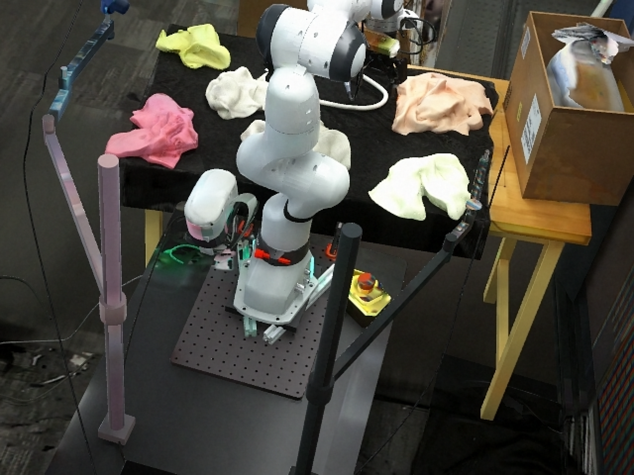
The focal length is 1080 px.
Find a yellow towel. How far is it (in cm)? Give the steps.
Pixel: (190, 45)
Edges: (192, 68), (194, 25)
Size in pixels = √((194 - 192)² + (68 - 25)²) = 43 px
Actual size ≈ 12.5 cm
Distance = focal length × actual size / size in pixels = 1080 × 12.5 / 43 = 314.0 cm
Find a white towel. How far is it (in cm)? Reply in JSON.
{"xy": [248, 92], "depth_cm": 289.2}
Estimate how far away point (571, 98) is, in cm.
262.7
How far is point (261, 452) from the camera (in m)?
2.278
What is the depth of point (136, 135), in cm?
274.9
